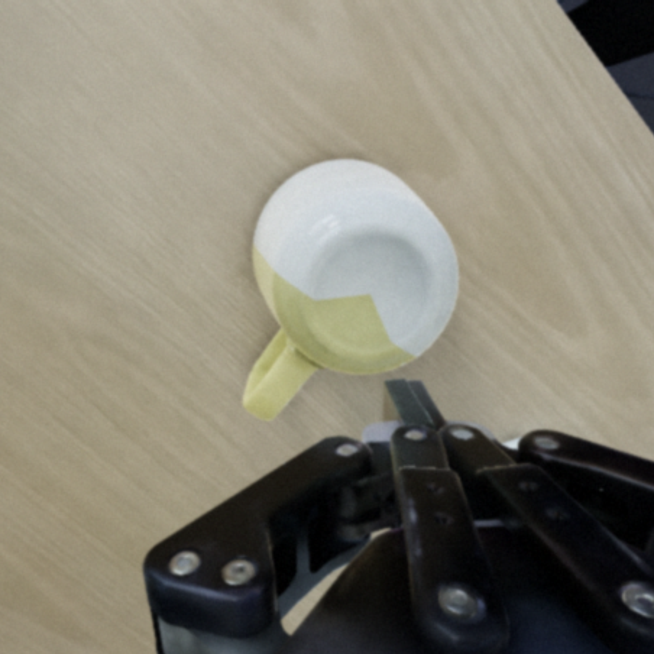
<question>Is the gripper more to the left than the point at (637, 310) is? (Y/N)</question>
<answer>Y.</answer>
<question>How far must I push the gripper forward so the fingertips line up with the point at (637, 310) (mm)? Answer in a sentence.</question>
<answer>The forward offset of the point at (637, 310) from the gripper's fingertips along the gripper's axis is 139 mm.</answer>
